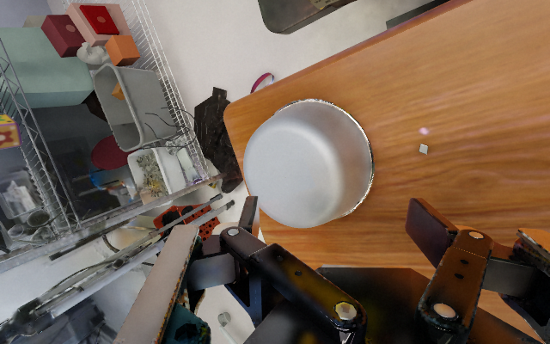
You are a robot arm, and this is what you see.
From the camera, how far is the metallic grey bowl seen at (316, 151)?
a. 11.4 cm
b. 19.8 cm
c. 34.4 cm

b

Depth to the surface at (191, 248), please.
a. 9.9 cm
b. 15.8 cm

a

As seen in the photo, which lies farther from the camera: the surface at (524, 242) or the surface at (546, 65)?
a. the surface at (546, 65)
b. the surface at (524, 242)

a

The metallic grey bowl seen at (316, 151) from the surface at (524, 242), distance?
a. 5.8 cm
b. 12.2 cm

b

depth of the surface at (359, 177)
a. 43.4 cm
b. 21.3 cm

b

Need the farther of the surface at (346, 1) and the surface at (430, 336) from the camera.
a. the surface at (346, 1)
b. the surface at (430, 336)

a

What is the distance between the camera and the surface at (124, 333)?
a. 26.8 cm
b. 13.2 cm
c. 6.5 cm
d. 3.2 cm

c

